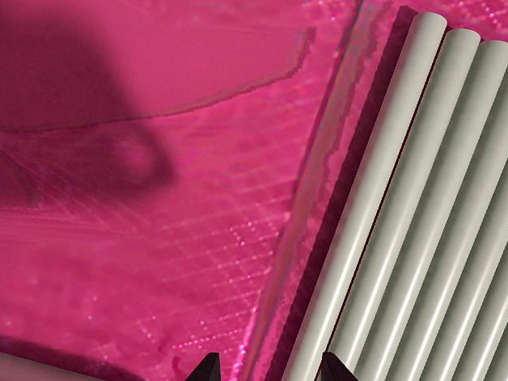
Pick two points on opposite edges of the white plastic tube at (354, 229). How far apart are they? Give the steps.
True size ≈ 1.7 cm
Endpoints: (338, 223), (367, 234)
Size in the image = √((367 - 338)² + (234 - 223)²) = 31 px
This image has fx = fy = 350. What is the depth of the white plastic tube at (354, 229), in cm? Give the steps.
Distance = focal length · true size / size in the image = 350 · 1.7 / 31 = 19.2 cm
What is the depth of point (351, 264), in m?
0.193
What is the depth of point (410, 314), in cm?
20.3
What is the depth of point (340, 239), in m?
0.194
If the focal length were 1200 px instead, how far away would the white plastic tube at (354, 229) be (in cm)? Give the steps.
Distance = focal length · true size / size in the image = 1200 · 1.7 / 31 = 65.8 cm
